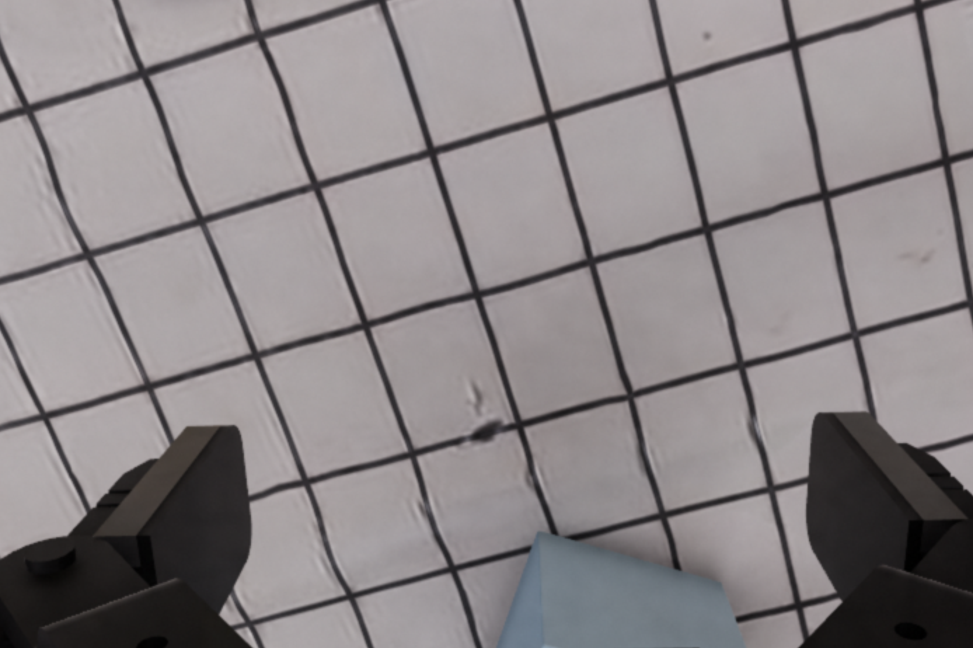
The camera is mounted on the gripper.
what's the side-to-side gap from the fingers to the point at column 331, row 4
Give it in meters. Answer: left by 0.057
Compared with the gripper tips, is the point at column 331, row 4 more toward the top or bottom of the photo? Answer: top
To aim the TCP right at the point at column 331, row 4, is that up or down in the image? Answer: up
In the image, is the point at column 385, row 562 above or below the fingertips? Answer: below
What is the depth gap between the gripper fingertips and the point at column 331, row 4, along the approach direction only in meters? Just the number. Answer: 0.167
